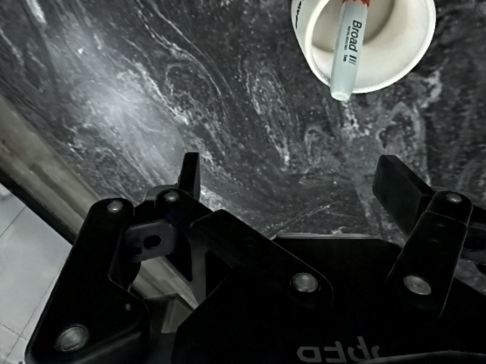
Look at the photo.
Q: What is the depth gap between the gripper fingertips and the marker at pixel (341, 66), along the approach direction only? (in centimeters) Tell me briefly.
A: About 9.9 centimetres along the axis.
Q: What is the depth gap between the gripper fingertips and the surface at (34, 69), along the approach direction only? (in centimeters) Tell me briefly.
A: About 24.9 centimetres along the axis.
Q: What is the depth gap between the gripper fingertips and the surface at (268, 189), along the approach direction only? (in centimeters) Tell me briefly.
A: About 25.1 centimetres along the axis.
